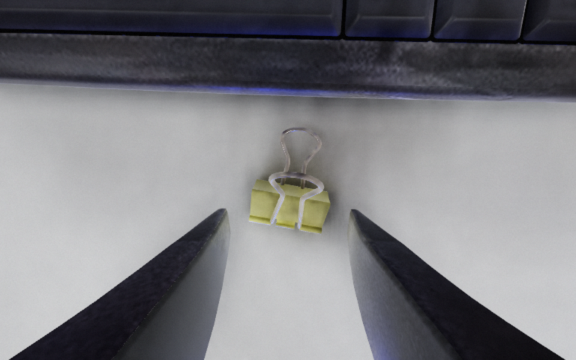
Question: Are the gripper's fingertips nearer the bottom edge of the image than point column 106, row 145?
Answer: Yes.

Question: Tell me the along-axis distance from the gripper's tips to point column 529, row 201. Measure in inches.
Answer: Roughly 0.6 in.

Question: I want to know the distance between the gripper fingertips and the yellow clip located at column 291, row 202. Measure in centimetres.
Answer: 0.8 cm from the fingertips.

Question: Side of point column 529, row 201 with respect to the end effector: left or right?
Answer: It's right for point column 529, row 201.

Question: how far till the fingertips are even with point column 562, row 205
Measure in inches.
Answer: Around 0.6 in to go.

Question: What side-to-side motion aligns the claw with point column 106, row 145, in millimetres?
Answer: Best guess: 64 mm left.

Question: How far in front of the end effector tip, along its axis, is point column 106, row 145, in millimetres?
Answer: 23 mm along the approach axis.

